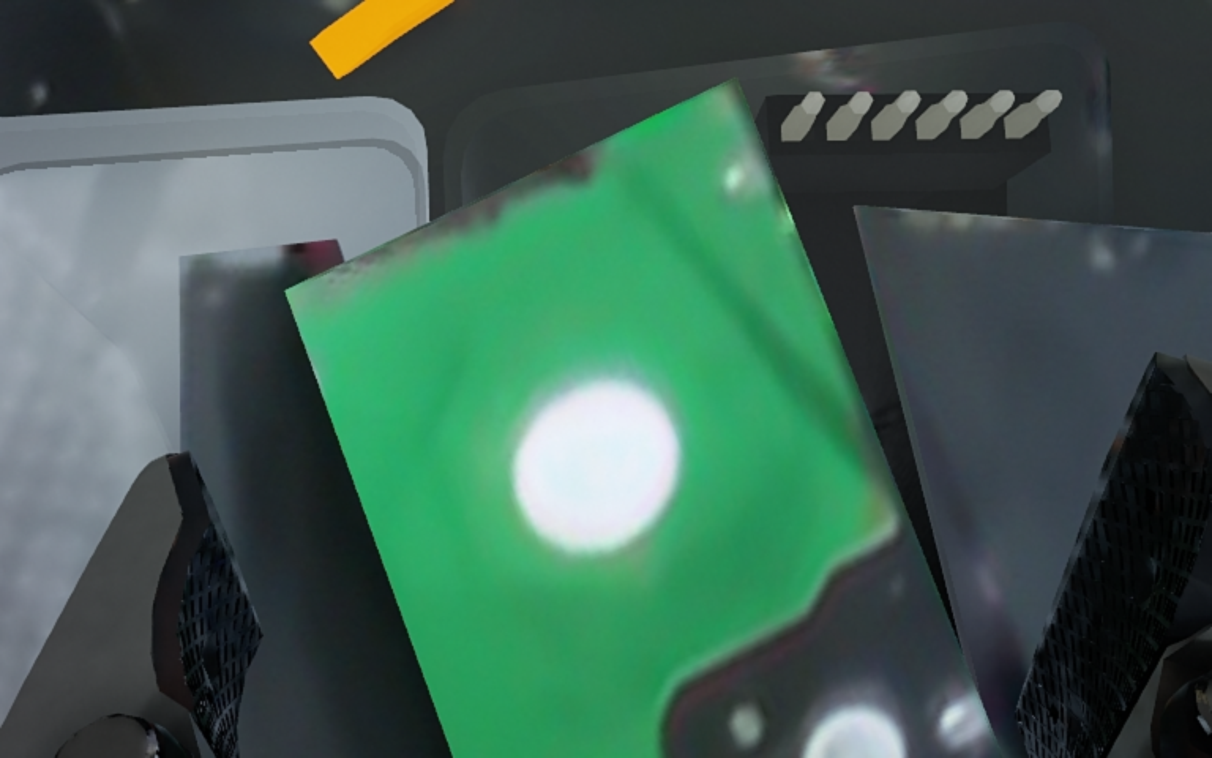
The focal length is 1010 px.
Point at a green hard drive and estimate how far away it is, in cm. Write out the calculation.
Pixel: (549, 553)
Edges: (397, 602), (869, 417)
Apparent size = √((869 - 397)² + (602 - 417)²) = 507 px
Physical size ≈ 6.8 cm
Distance = focal length × physical size / apparent size = 1010 × 6.8 / 507 = 13.5 cm
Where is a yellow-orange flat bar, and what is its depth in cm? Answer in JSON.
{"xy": [390, 18], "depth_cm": 19.6}
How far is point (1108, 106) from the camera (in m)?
0.171
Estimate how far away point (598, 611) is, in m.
0.133
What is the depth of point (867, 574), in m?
0.137
